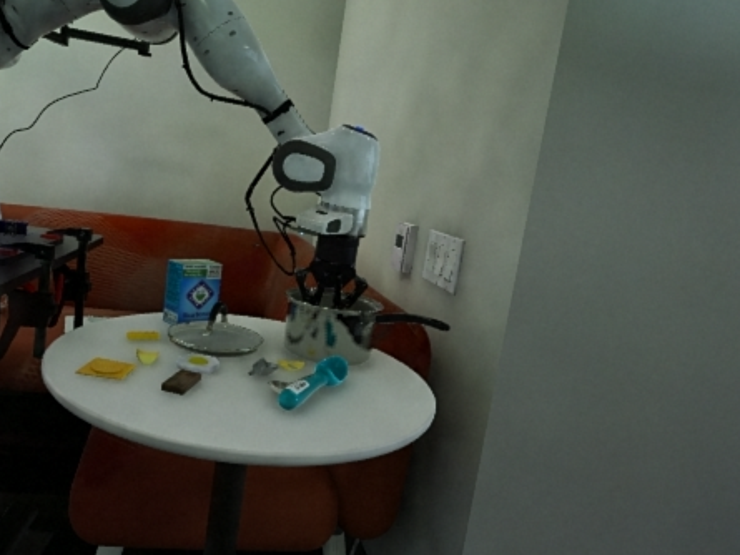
In this photo, of the glass pot lid seen at 197,336 and the surface at 730,105, the more distant one is the surface at 730,105.
In this image, the depth of the surface at 622,487 is roughly 119.6 cm.
The picture puts the teal utensil seen at 323,374 at a depth of 86.9 cm.
The distance separating the teal utensil seen at 323,374 and the glass pot lid seen at 197,336 is roughly 23.9 cm.
In this image, the depth of the surface at 616,401 is roughly 115.0 cm.
The picture puts the surface at 7,527 at a depth of 134.6 cm.
Between the surface at 513,286 and the surface at 488,5, the one that comes first in depth is the surface at 513,286.
